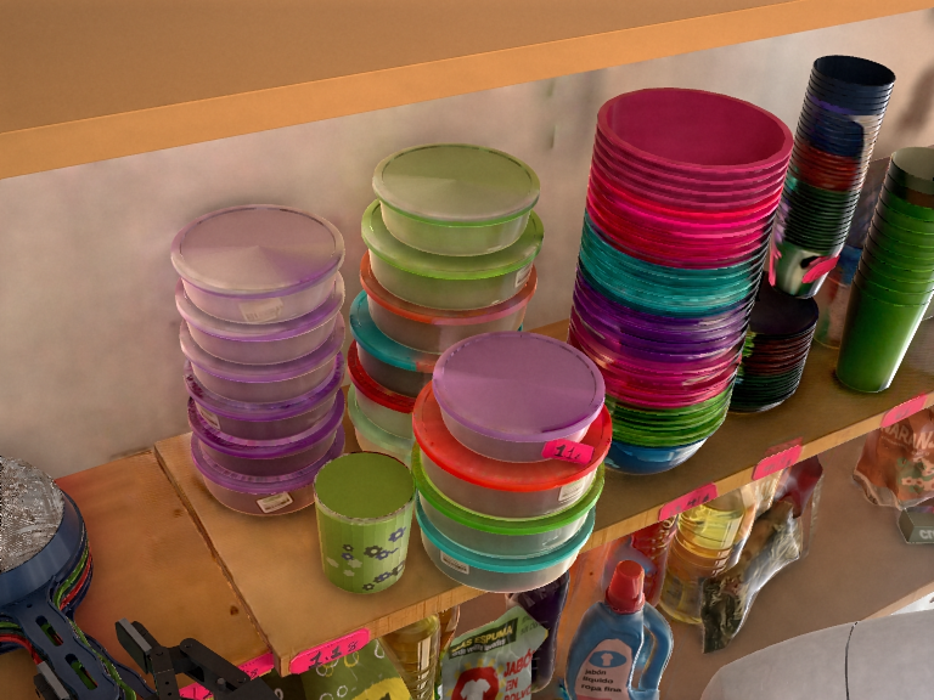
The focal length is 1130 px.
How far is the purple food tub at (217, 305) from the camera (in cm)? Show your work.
Physical span ≈ 10.1 cm
Edges: (192, 302), (328, 297)
Span in pixels = √((328 − 192)² + (302 − 297)²) = 136 px
Depth = focal length × physical span ÷ span in pixels = 1130 × 10.1 ÷ 136 = 83.9 cm
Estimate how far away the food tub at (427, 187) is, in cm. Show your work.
Physical span ≈ 12.4 cm
Edges: (379, 199), (538, 199)
Span in pixels = 538 − 379 = 159 px
Depth = focal length × physical span ÷ span in pixels = 1130 × 12.4 ÷ 159 = 88.1 cm
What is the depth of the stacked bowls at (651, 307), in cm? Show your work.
Physical span ≈ 32.9 cm
Edges: (612, 470), (704, 91)
Span in pixels = √((704 − 612)² + (470 − 91)²) = 390 px
Depth = focal length × physical span ÷ span in pixels = 1130 × 32.9 ÷ 390 = 95.3 cm
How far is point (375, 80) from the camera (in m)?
0.623
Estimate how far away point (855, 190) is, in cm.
101.0
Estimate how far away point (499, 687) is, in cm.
117.7
